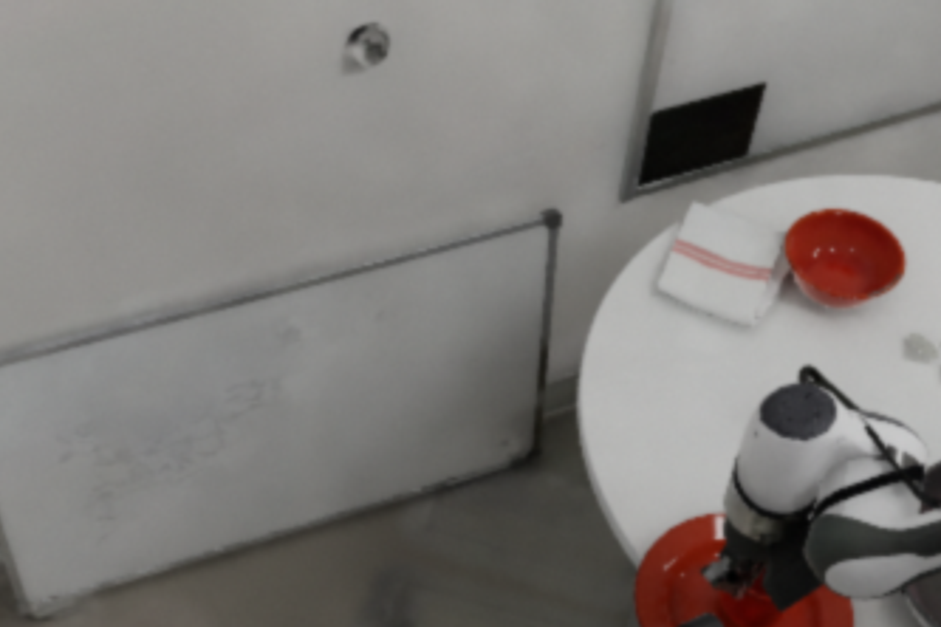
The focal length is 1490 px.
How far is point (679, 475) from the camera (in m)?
1.902
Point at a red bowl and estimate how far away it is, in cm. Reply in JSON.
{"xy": [829, 252], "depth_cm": 213.1}
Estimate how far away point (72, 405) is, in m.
2.282
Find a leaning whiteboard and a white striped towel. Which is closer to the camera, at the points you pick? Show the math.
Leaning whiteboard: at (77, 444), depth ~ 234.6 cm
White striped towel: at (733, 272), depth ~ 209.1 cm
Compare the depths: 209.1 < 234.6
Closer to the camera: white striped towel
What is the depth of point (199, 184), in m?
2.075
